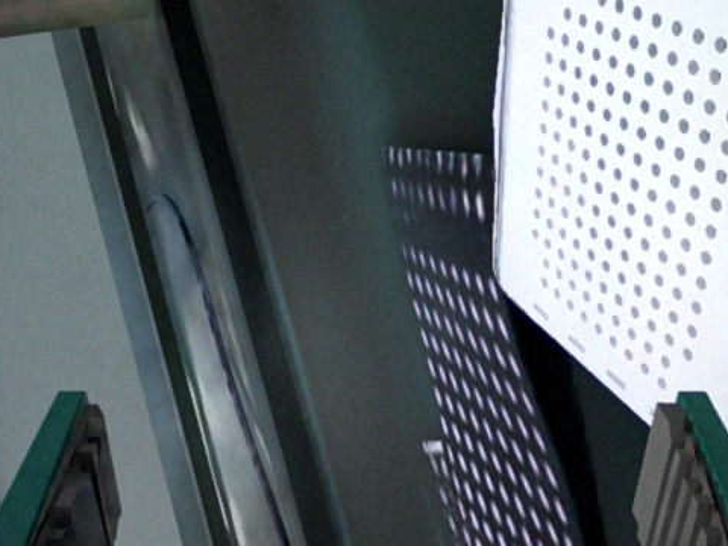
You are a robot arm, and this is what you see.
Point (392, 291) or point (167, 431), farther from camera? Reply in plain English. Comparing how far point (392, 291) and point (167, 431) are from the camera, the farther is point (167, 431).
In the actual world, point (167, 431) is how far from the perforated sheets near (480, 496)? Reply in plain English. Taking depth into account, point (167, 431) and the perforated sheets near (480, 496) are 1353mm apart.
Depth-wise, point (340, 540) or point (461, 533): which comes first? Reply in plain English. Point (340, 540) and point (461, 533) differ in depth, and the closer of them is point (461, 533).
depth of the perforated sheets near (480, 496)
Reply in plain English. The range from the camera to the perforated sheets near (480, 496) is 389mm.
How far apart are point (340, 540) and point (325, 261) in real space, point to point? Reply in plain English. A string stretched from point (340, 540) to point (325, 261) would measure 230mm.
